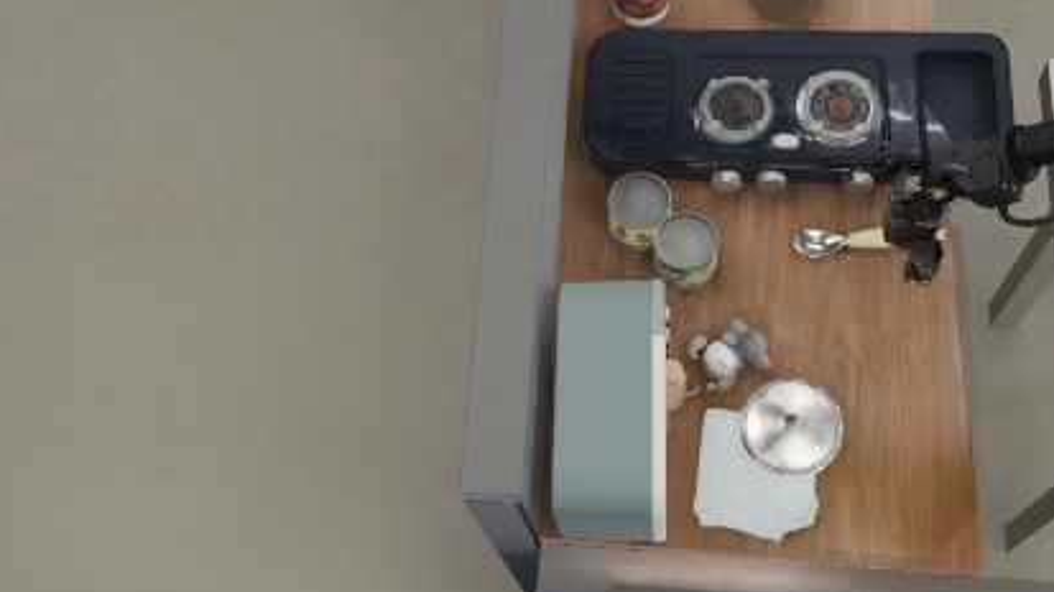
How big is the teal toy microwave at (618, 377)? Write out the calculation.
Actual span ≈ 23.1 cm
Edges: (613, 540), (622, 281)
Span in the image = √((622 - 613)² + (540 - 281)²) = 259 px
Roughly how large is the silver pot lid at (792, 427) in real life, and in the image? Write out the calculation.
Actual span ≈ 9.8 cm
Edges: (740, 427), (844, 427)
Span in the image = 844 - 740 = 104 px
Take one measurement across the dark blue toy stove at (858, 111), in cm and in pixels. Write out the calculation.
Actual span ≈ 43.4 cm
Edges: (584, 108), (1013, 113)
Span in the image = √((1013 - 584)² + (113 - 108)²) = 429 px
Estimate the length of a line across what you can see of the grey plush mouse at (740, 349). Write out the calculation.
Actual span ≈ 6.5 cm
Edges: (704, 367), (765, 338)
Span in the image = √((765 - 704)² + (367 - 338)²) = 68 px
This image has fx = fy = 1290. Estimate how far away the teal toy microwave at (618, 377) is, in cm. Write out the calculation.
Depth = focal length × actual span / span in the image = 1290 × 23.1 / 259 = 115.1 cm
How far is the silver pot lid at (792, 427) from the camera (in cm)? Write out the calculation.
Depth = focal length × actual span / span in the image = 1290 × 9.8 / 104 = 121.6 cm
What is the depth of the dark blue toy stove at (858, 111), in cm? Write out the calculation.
Depth = focal length × actual span / span in the image = 1290 × 43.4 / 429 = 130.5 cm
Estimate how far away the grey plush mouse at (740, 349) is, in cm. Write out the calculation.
Depth = focal length × actual span / span in the image = 1290 × 6.5 / 68 = 123.3 cm
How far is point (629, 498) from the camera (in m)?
1.08
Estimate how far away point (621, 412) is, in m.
1.10
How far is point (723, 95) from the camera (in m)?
1.33
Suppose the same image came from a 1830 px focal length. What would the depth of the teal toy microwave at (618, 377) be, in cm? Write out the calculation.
Depth = focal length × actual span / span in the image = 1830 × 23.1 / 259 = 163.2 cm
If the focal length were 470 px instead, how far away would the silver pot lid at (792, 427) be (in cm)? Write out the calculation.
Depth = focal length × actual span / span in the image = 470 × 9.8 / 104 = 44.3 cm
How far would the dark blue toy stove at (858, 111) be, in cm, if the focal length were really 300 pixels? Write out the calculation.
Depth = focal length × actual span / span in the image = 300 × 43.4 / 429 = 30.3 cm
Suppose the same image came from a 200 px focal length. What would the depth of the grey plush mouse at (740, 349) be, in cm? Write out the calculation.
Depth = focal length × actual span / span in the image = 200 × 6.5 / 68 = 19.1 cm
